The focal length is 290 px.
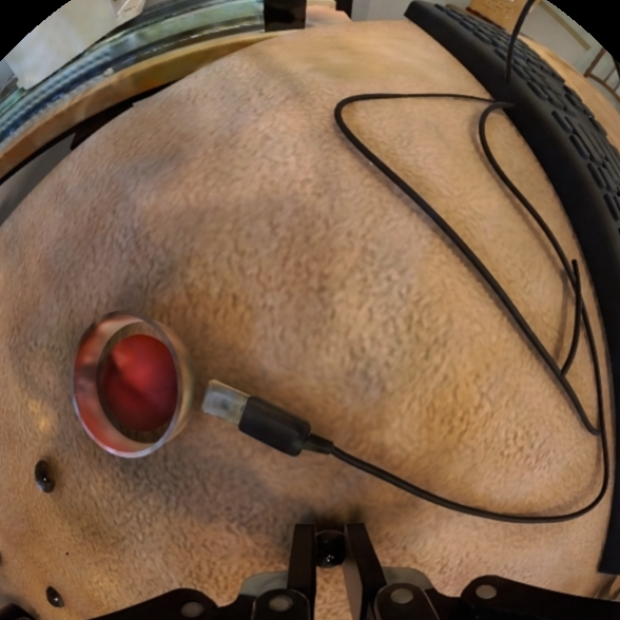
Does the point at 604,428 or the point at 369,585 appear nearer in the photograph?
the point at 369,585

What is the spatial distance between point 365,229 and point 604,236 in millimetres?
120

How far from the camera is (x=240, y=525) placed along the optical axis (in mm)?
77

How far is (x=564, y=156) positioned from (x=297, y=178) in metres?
0.136

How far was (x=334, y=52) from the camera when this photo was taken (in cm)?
12.2

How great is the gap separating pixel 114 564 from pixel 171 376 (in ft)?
0.311

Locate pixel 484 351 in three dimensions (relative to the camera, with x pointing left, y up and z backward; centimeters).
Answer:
(-6.2, -1.3, -8.9)

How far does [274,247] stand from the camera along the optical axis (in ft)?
0.317

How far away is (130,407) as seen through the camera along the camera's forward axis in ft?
0.273

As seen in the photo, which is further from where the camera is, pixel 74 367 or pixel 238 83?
pixel 238 83

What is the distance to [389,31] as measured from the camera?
0.134m

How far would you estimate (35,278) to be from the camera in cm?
9.5

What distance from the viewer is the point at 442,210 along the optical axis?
0.099 metres

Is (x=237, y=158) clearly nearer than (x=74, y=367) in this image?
No

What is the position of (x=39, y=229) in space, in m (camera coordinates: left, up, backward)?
(0.142, 0.049, -0.102)

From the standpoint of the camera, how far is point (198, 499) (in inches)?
3.08

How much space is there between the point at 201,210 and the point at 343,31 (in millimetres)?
167

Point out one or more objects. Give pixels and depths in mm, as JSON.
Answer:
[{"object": "black keyboard", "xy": [554, 138], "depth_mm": 93}]
